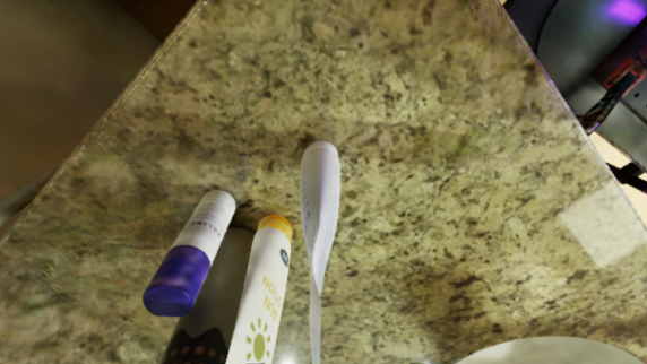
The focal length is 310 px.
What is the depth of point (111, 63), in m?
0.779
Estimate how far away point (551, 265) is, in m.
0.365
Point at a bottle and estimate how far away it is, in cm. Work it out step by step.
Position in the image: (207, 216)
Edge pixels: (190, 217), (225, 232)
Size in the image = sqrt((225 - 190)**2 + (232 - 217)**2) = 38 px
Physical size ~ 3.3 cm
Distance = focal length * physical size / size in the image = 310 * 3.3 / 38 = 26.9 cm
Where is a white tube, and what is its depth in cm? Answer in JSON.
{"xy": [268, 297], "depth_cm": 24.3}
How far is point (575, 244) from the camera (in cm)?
35.4
